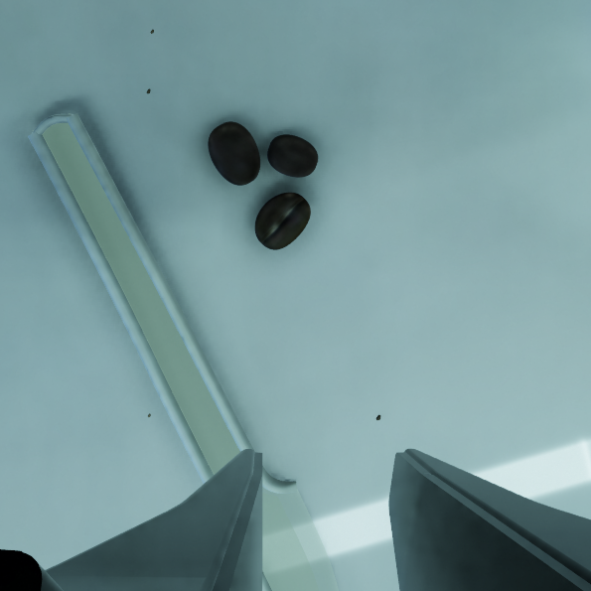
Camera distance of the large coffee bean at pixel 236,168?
around 0.16 metres

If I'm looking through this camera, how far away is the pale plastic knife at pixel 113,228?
around 0.16 metres

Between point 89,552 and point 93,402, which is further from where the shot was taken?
point 93,402

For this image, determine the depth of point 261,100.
around 0.16 metres

